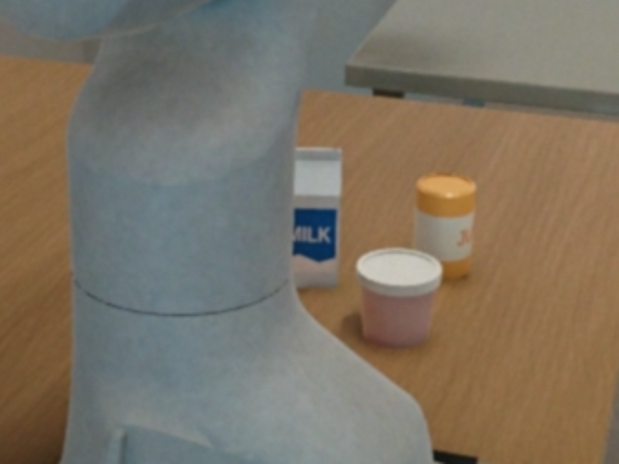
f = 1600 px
Please tell me whether pixel [285, 415] or pixel [11, 81] is farther from the camera.
=> pixel [11, 81]
What's the distance to pixel [388, 311] from the camera position?
=> 104.9 cm
Would you say pixel [607, 99] sits under 70 cm away from the camera?
=> nope
Of pixel [276, 73] and pixel [572, 158], which is a longer way from the camera?
=> pixel [572, 158]
